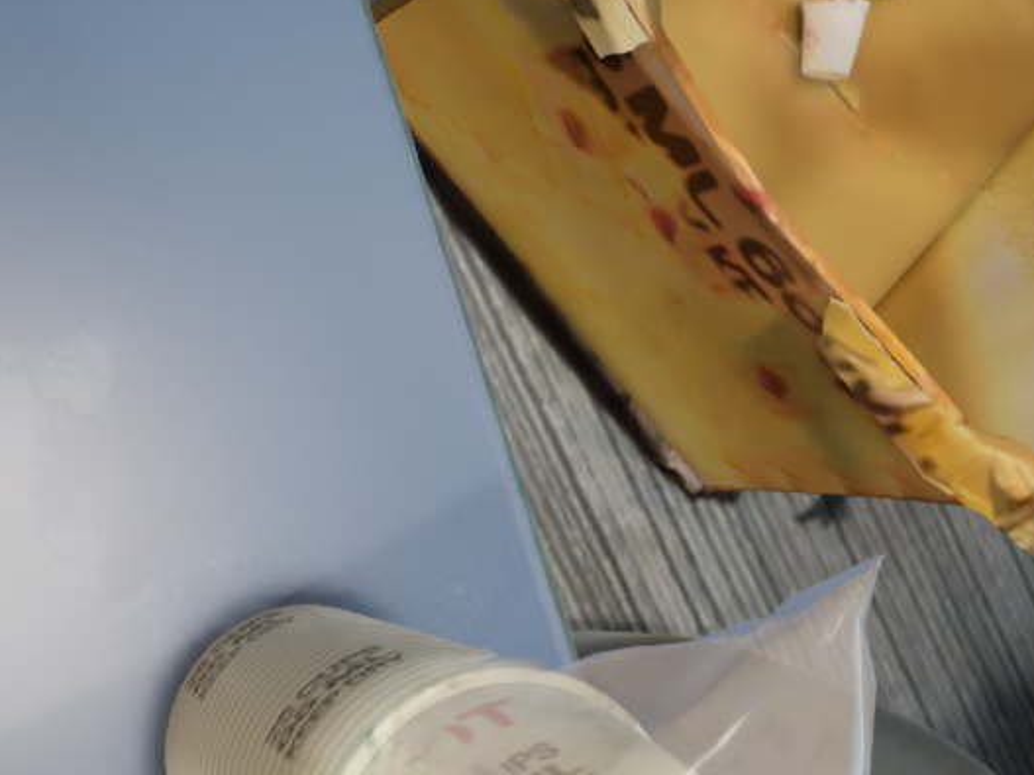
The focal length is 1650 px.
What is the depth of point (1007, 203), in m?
1.386
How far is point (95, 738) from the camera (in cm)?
32.5
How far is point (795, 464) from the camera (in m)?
1.189
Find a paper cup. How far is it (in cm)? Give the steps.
Position in the image: (836, 18)
Opposite edges: (802, 36), (861, 36)
Size in pixels = 861 - 802 = 59 px
Actual size ~ 4.8 cm
Distance = focal length * actual size / size in pixels = 1650 * 4.8 / 59 = 134.2 cm
